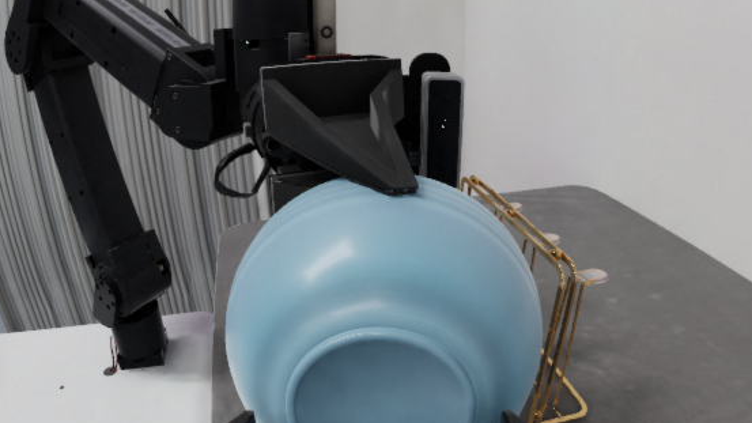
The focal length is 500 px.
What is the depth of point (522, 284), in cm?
15.4
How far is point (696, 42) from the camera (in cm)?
69.7
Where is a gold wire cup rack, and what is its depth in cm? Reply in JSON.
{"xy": [555, 255], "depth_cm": 37.2}
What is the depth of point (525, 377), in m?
0.15
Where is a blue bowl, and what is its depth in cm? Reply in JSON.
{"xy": [385, 366], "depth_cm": 13.1}
